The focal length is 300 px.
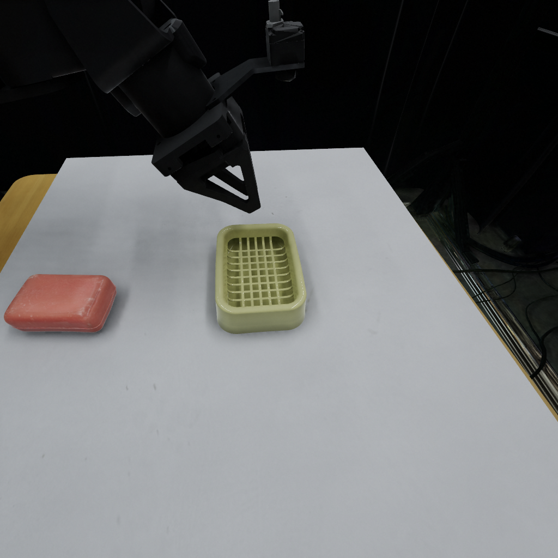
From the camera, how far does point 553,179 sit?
1.149m

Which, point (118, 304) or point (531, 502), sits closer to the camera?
point (531, 502)

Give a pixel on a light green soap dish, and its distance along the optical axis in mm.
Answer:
(296, 309), 277 mm

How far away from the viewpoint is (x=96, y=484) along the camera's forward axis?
21.0 cm

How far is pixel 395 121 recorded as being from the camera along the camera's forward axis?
132.7 cm

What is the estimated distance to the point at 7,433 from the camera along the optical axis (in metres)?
0.228

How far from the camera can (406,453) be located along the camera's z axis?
23.1 cm

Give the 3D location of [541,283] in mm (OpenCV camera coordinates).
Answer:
(1075, 19, 1248)

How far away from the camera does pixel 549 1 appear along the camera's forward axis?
0.892m

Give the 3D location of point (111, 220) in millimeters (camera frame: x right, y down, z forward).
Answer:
(-215, -74, 391)

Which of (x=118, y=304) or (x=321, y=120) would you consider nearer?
(x=118, y=304)

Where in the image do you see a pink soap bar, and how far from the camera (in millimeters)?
[32,306], 267 millimeters

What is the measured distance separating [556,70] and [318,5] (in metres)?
0.890

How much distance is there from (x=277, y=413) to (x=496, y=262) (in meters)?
1.439

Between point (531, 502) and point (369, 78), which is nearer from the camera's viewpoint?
point (531, 502)

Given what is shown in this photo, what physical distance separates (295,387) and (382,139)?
1.421m

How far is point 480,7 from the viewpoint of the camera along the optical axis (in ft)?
3.688

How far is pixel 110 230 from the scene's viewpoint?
0.379 metres

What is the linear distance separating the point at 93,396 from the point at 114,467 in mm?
60
